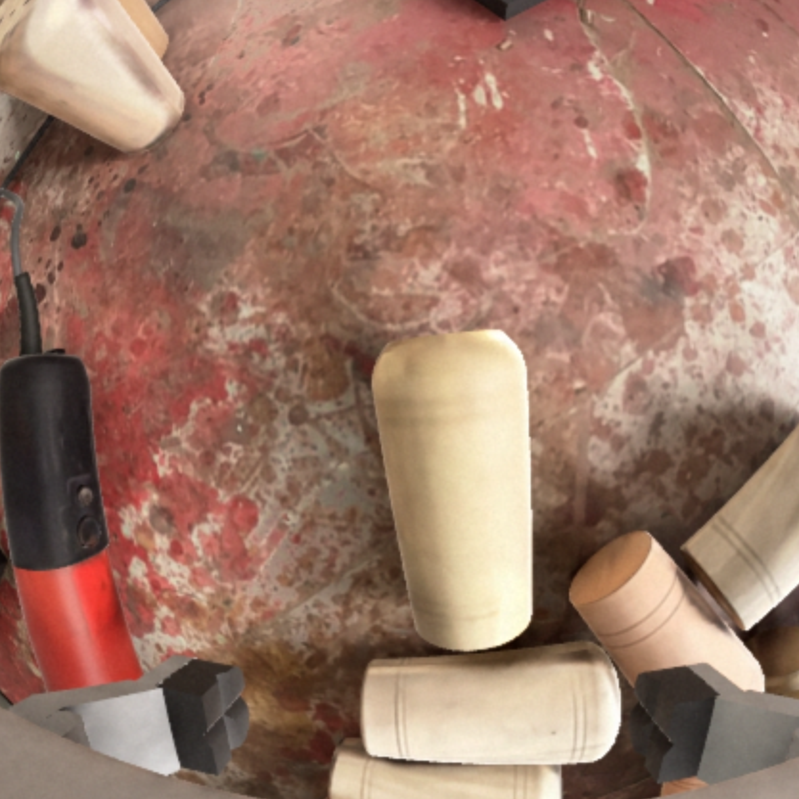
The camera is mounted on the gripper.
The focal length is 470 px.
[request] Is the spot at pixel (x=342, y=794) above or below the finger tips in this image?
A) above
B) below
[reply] B) below
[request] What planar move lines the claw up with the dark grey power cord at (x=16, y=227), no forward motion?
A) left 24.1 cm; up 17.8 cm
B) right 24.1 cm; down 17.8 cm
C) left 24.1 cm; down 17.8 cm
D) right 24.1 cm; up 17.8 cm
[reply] A) left 24.1 cm; up 17.8 cm
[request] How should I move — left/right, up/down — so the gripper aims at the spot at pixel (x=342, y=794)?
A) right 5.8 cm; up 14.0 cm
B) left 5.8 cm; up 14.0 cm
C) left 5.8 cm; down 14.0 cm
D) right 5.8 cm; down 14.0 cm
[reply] C) left 5.8 cm; down 14.0 cm
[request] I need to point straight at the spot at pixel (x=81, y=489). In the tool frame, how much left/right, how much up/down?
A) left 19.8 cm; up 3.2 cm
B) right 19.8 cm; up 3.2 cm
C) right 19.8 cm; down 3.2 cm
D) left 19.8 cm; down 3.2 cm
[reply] A) left 19.8 cm; up 3.2 cm
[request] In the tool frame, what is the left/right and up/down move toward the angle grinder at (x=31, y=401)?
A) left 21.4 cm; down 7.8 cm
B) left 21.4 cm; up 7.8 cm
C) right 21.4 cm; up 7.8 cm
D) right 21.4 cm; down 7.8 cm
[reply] B) left 21.4 cm; up 7.8 cm
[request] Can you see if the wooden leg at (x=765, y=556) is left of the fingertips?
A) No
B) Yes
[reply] A) No
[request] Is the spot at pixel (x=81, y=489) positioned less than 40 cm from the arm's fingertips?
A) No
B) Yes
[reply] B) Yes
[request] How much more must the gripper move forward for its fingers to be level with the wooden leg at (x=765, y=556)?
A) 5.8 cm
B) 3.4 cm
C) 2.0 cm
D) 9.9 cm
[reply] D) 9.9 cm
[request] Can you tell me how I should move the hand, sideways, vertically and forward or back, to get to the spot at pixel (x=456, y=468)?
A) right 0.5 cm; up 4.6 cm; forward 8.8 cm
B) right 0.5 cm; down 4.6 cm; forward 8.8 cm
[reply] A) right 0.5 cm; up 4.6 cm; forward 8.8 cm
